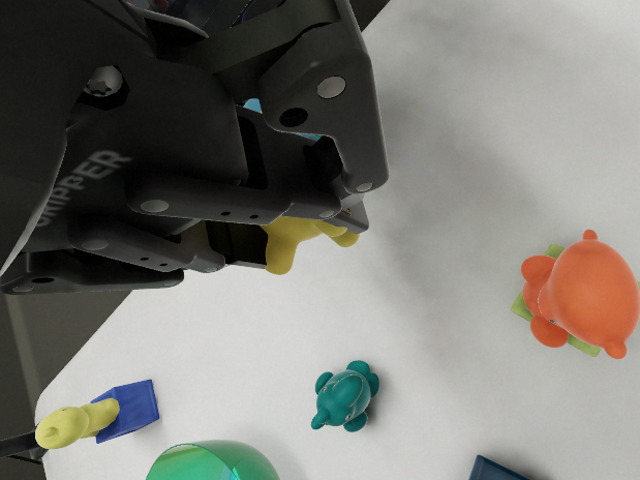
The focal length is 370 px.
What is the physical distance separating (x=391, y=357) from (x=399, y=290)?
0.063 m

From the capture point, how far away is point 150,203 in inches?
3.31

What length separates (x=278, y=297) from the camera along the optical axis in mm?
418

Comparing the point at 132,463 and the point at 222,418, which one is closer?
the point at 222,418

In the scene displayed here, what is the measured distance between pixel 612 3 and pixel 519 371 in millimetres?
304

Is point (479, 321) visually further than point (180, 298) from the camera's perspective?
No

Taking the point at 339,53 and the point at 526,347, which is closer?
the point at 339,53

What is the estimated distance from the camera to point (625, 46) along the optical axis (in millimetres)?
287

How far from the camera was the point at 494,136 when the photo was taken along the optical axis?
12.83 inches

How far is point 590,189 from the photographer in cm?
28.6

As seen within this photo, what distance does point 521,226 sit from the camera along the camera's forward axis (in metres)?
0.306

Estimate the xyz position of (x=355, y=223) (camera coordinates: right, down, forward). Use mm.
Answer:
(15, -7, 152)

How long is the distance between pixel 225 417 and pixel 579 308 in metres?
0.392

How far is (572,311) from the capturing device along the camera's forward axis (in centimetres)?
17.5

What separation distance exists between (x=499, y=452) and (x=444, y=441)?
0.142 ft

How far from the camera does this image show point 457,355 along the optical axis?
31.8 cm

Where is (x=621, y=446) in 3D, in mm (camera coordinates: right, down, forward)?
(213, 145, 258)
